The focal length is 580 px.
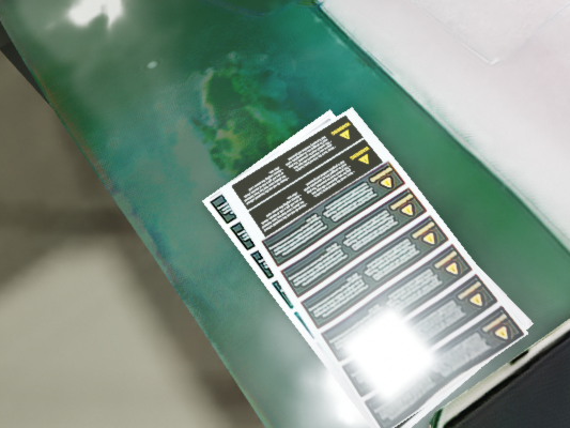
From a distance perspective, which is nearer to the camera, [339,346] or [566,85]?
[339,346]

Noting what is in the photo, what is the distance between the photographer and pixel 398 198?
0.445m

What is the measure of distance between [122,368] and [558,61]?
1024mm

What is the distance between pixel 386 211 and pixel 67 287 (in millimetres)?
1013

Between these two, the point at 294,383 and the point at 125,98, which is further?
the point at 125,98

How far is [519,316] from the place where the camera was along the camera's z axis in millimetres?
408

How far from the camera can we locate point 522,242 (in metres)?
0.430

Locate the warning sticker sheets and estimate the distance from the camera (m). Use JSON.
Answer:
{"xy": [321, 181], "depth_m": 0.453}

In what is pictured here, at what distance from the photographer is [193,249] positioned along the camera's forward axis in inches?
17.72

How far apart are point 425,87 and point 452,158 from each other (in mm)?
67

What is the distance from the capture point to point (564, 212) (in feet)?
1.411

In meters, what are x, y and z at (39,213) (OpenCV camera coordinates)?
(-0.564, -0.001, 1.347)

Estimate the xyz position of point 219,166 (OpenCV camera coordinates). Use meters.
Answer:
(-0.053, -0.039, 0.474)

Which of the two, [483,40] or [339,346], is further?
[483,40]

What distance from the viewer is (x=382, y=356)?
15.89 inches

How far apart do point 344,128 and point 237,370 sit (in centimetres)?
20.5

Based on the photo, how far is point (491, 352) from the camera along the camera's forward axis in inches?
15.68

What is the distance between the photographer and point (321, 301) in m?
0.421
